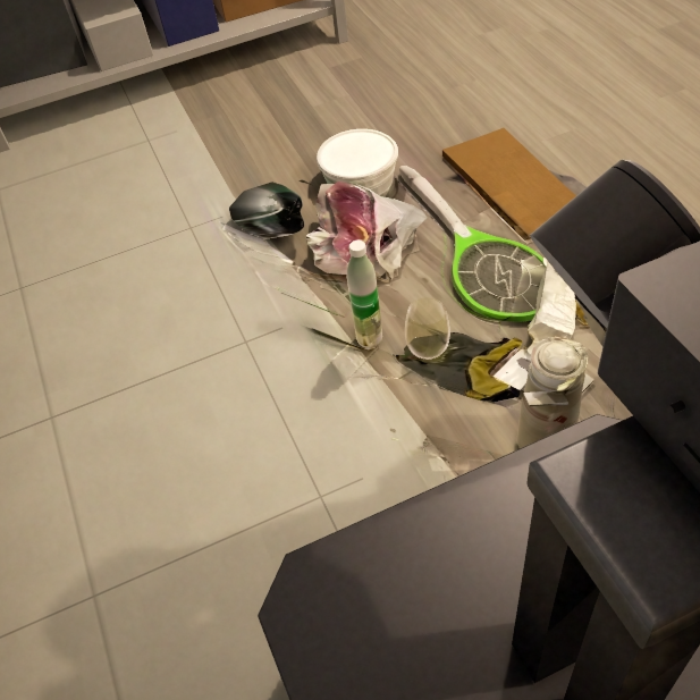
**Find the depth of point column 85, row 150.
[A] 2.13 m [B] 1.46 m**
A

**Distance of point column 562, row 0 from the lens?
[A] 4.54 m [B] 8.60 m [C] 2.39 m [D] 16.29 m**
C

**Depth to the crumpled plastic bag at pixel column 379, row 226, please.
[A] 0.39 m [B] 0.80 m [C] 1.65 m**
C

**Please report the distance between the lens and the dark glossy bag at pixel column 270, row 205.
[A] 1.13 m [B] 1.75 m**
B

